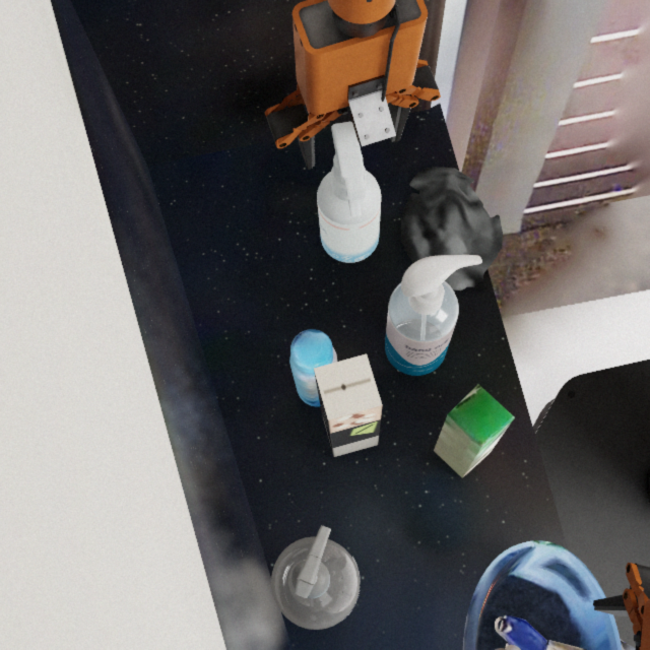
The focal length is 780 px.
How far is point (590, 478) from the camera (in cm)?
127.4
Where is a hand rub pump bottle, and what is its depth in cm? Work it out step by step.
Position in the image: (428, 342)
Edges: (386, 324), (453, 331)
Size in the image = √((453 − 386)² + (331 − 324)²) = 67 px
Physical size ≈ 6.5 cm
Depth = focal length × physical size / size in the image = 780 × 6.5 / 67 = 75.7 cm
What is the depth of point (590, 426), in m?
1.304
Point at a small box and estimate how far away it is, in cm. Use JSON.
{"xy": [354, 395], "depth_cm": 65.1}
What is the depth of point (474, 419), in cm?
66.2
